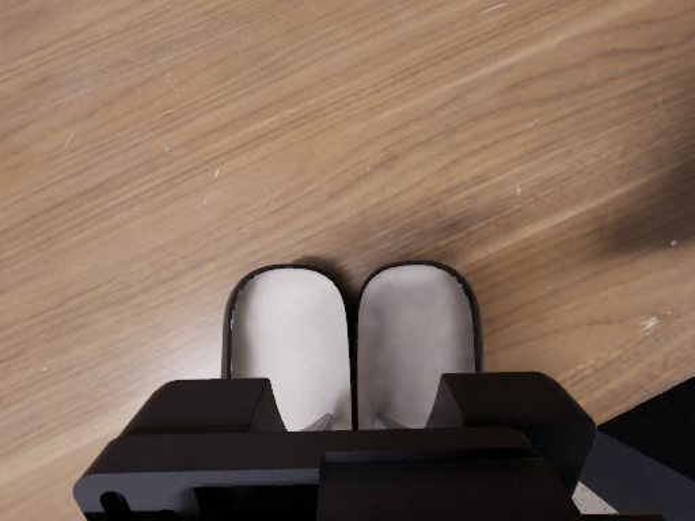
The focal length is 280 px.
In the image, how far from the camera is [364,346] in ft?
0.51

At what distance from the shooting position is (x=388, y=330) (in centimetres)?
15.4

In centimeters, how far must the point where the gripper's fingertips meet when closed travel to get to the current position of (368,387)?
1.8

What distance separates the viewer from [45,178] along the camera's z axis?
6.90 inches

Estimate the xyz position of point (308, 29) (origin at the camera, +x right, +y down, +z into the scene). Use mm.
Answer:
(-26, -154, 188)

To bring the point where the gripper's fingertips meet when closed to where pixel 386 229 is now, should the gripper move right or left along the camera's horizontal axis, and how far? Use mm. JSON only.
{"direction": "right", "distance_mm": 20}

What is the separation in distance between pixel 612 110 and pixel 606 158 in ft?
0.11

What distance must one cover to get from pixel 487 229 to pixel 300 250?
114mm

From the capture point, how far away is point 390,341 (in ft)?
0.50

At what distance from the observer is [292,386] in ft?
0.48

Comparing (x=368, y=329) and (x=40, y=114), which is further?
(x=40, y=114)

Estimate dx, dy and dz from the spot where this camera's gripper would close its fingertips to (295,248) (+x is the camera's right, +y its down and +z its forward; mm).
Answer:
(-35, -90, 22)

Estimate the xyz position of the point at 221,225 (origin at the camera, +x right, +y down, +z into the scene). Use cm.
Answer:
(-7.6, -2.1, 17.1)

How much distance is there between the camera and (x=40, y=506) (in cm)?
15.1

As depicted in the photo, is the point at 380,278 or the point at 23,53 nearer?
the point at 380,278

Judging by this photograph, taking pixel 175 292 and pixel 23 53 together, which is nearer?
pixel 175 292

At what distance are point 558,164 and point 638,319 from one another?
102 millimetres

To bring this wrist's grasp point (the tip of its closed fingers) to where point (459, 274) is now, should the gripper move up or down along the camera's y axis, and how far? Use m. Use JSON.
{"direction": "up", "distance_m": 0.077}

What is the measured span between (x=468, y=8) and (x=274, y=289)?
224 millimetres

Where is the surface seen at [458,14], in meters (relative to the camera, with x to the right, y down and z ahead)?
(0.074, -0.165, 0.190)

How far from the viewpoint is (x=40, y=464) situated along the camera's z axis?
15.4cm

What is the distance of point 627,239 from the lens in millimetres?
169

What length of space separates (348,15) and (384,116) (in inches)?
3.02

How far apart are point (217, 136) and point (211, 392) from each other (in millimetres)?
176

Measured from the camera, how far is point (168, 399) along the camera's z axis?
0.05 m
